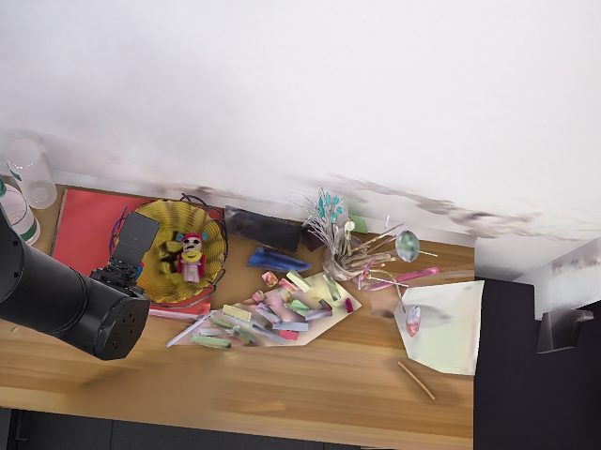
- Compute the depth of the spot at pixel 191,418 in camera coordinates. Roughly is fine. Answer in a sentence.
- The distance from the camera to the spot at pixel 191,418 comes out to 4 feet.
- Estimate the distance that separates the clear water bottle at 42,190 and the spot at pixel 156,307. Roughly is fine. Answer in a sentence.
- The Euclidean distance from the clear water bottle at 42,190 to the spot at pixel 156,307 measures 1 foot.
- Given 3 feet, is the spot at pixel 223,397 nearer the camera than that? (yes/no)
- no
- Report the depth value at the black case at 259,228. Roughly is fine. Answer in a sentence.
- The distance from the camera to the black case at 259,228 is 4 feet.
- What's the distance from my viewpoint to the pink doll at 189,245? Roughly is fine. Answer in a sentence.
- Relative to the camera, the pink doll at 189,245 sits at a depth of 4 feet.
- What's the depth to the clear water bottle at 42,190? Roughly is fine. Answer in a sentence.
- The camera is separated from the clear water bottle at 42,190 by 4 feet.
